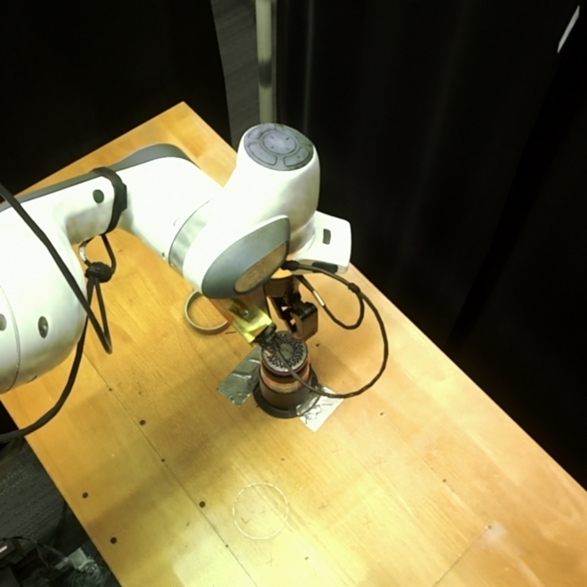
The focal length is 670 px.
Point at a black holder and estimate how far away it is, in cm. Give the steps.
Position in the image: (269, 396)
Edge pixels: (255, 385), (297, 406)
Size in the image = sqrt((297 - 255)**2 + (406 - 385)**2) = 47 px
Actual size ~ 7.7 cm
Distance from the camera = focal length * actual size / size in the image = 670 * 7.7 / 47 = 109.8 cm
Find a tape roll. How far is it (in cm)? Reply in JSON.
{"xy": [219, 328], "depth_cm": 109.2}
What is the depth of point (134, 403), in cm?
105.2
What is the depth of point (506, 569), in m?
0.934
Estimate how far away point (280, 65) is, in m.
1.550
